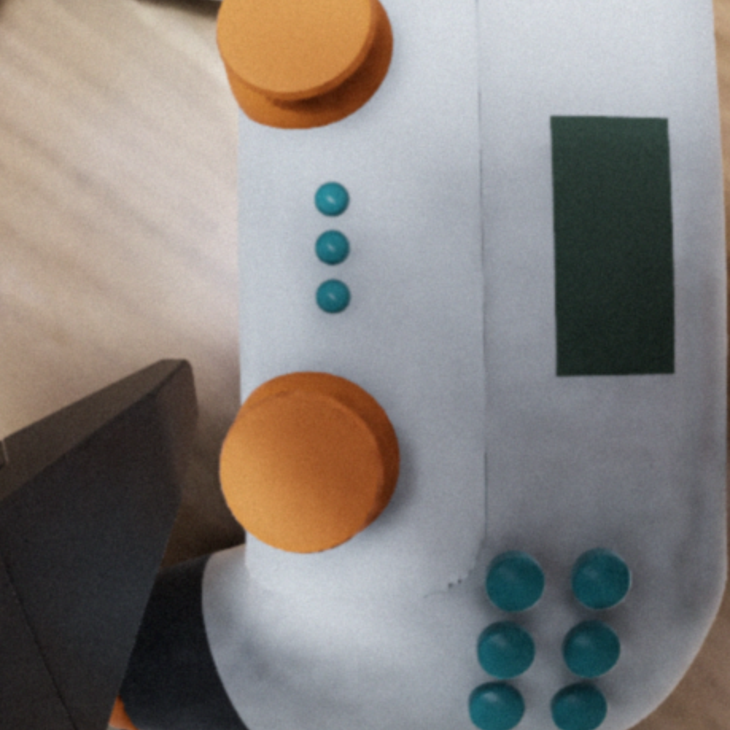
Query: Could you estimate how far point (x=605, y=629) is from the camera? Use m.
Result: Roughly 0.086 m
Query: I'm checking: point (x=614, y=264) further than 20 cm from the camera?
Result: No
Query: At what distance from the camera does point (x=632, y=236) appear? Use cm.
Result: Roughly 8.7 cm
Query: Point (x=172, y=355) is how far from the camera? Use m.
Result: Roughly 0.143 m
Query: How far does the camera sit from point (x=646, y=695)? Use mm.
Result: Roughly 91 mm
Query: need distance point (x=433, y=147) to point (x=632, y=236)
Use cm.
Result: Roughly 2.5 cm
